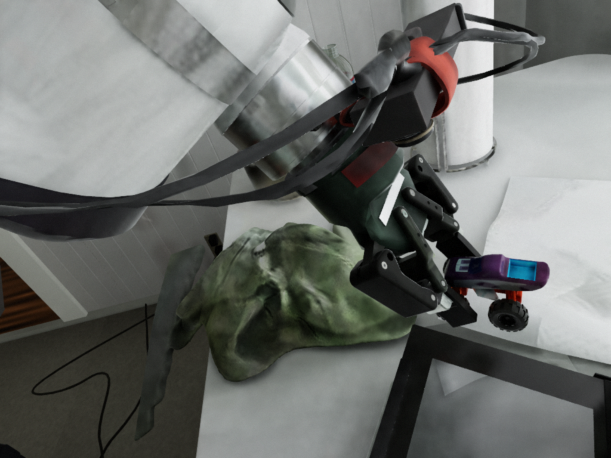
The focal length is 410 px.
the green cloth at x=283, y=292 observed depth (centimeters): 50
the paper towel holder at x=458, y=170 vs the spot at pixel x=441, y=347 farther: paper towel holder at x=458, y=170
the spot at pixel x=42, y=351 range from camera (centimeters): 173
